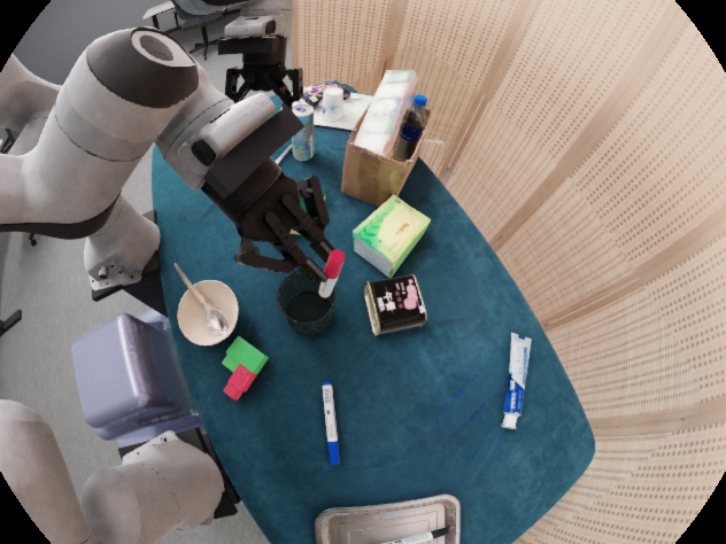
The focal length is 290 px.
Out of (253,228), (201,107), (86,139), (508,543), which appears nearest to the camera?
(86,139)

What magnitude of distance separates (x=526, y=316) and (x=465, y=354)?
182mm

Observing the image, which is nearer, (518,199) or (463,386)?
(463,386)

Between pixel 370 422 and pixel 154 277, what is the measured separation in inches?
21.80

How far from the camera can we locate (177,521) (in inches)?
8.25

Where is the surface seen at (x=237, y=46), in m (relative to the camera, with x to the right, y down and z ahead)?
(-0.183, -0.328, 0.295)

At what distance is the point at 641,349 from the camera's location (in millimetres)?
588

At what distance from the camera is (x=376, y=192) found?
23.09 inches

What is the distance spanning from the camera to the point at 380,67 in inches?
45.60

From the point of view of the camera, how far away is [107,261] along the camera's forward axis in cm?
41.4

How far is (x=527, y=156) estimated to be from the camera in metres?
0.958

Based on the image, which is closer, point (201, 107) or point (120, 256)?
point (201, 107)

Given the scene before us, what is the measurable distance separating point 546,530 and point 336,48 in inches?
87.26

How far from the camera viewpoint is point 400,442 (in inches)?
16.91

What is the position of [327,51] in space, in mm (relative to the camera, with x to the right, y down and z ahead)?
(-177, -1115, 1130)

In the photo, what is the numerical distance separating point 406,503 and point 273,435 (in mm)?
254

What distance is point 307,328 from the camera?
441mm
